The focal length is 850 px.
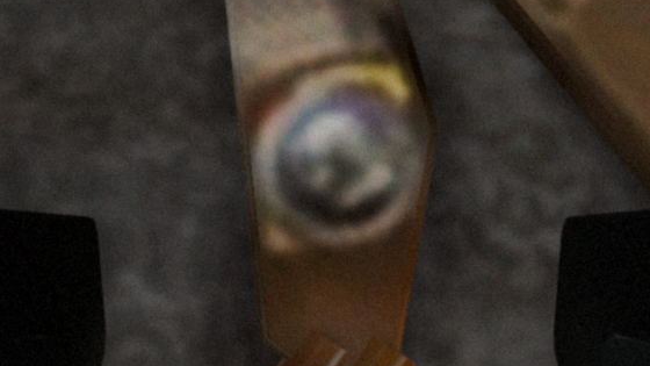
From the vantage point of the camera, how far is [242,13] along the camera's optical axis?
0.094m

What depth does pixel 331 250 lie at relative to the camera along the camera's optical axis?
3.58 inches

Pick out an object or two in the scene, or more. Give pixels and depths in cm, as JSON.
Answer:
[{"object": "brown handled scissors", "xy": [317, 235], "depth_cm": 9.1}]

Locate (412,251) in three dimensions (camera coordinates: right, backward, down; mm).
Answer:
(9, -91, 7)

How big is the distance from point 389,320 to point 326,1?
0.035 metres

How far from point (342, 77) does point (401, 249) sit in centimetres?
2.0

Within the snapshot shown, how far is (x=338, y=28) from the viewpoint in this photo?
94 mm

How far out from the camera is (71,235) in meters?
0.076

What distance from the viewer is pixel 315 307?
90mm

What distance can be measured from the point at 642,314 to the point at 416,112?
3.7 cm

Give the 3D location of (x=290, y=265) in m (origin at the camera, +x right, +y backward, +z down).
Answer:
(-0.004, -0.091, 0.009)

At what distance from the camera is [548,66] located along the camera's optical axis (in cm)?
10.0

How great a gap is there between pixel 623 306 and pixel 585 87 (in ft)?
0.122

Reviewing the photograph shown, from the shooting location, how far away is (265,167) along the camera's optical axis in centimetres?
9.2

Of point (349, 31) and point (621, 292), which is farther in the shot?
point (349, 31)

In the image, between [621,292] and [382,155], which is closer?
[621,292]

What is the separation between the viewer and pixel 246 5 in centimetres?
9.4
